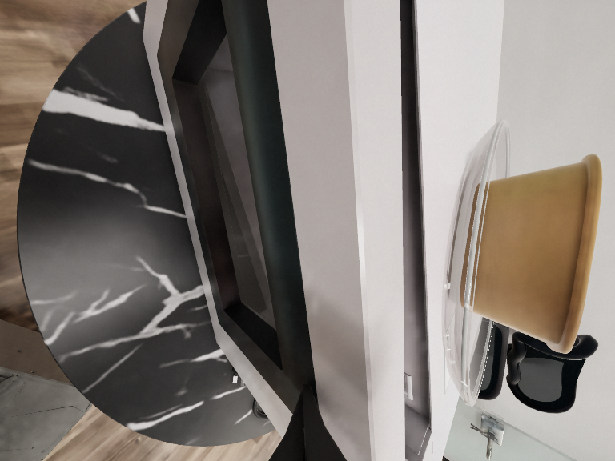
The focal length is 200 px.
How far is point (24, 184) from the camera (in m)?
0.166
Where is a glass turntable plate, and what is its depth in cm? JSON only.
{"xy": [468, 375], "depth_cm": 11.5}
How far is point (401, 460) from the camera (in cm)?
10.4
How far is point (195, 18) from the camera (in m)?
0.109
